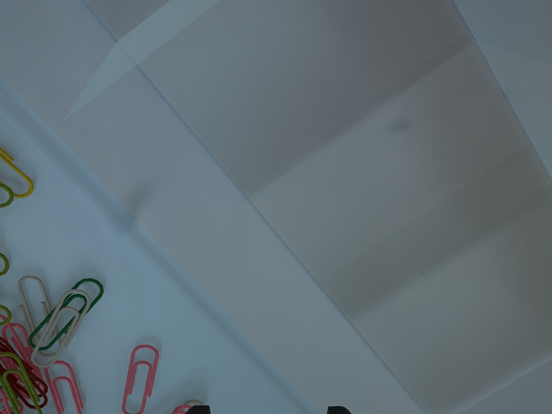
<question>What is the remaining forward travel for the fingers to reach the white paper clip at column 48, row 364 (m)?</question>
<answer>approx. 0.07 m</answer>
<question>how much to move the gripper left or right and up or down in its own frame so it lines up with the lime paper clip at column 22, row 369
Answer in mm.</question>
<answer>71 mm left / 40 mm down</answer>
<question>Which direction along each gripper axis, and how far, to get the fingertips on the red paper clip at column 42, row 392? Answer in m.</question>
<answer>0.07 m left / 0.05 m down / 0.07 m forward</answer>
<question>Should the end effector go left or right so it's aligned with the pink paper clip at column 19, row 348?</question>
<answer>left</answer>
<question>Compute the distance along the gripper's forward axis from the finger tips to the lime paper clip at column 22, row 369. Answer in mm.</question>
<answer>approx. 66 mm</answer>
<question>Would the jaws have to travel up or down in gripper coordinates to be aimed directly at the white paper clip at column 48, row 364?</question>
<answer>down</answer>
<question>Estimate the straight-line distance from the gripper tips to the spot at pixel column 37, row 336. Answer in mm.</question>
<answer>approx. 106 mm</answer>
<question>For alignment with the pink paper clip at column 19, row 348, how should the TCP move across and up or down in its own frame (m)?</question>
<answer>0.07 m left / 0.04 m down</answer>
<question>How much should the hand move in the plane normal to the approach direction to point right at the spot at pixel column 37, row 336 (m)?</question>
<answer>0.07 m left / 0.03 m down</answer>
